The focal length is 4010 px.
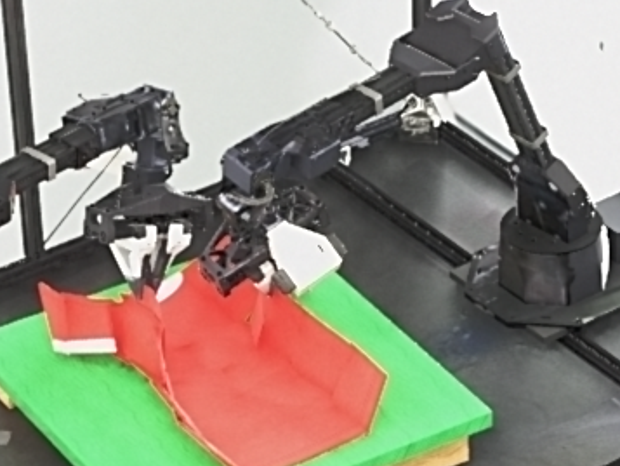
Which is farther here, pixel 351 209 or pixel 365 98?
pixel 351 209

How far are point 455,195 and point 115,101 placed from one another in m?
0.708

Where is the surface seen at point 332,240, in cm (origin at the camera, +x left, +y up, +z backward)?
(-2.5, -0.8, -435.3)

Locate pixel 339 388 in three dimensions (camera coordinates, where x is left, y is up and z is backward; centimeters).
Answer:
(-3.3, -17.4, -449.1)

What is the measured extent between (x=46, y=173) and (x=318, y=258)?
1.012 feet

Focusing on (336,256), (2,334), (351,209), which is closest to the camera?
(336,256)

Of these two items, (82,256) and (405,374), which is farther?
(82,256)

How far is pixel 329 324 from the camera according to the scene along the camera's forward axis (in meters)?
4.648

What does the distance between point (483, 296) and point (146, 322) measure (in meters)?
0.462

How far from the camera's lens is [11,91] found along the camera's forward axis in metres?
4.760

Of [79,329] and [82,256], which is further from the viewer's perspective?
[82,256]

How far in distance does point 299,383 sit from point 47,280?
48.0 centimetres

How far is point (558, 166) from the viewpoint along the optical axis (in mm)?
4668

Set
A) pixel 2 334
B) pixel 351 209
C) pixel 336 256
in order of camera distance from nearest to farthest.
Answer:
pixel 336 256 < pixel 2 334 < pixel 351 209

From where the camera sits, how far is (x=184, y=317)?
466.2cm

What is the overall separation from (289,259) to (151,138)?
0.769 ft

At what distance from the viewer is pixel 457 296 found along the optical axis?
481.5 centimetres

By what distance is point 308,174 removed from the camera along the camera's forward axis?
435.5cm

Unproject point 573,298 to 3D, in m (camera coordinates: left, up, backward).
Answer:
(-0.312, -0.077, -4.733)

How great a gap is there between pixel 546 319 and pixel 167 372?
47.6 centimetres

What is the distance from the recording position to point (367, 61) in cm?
504.4

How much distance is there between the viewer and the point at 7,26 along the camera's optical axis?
470.6 cm

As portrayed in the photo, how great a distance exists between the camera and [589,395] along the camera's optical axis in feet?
15.195
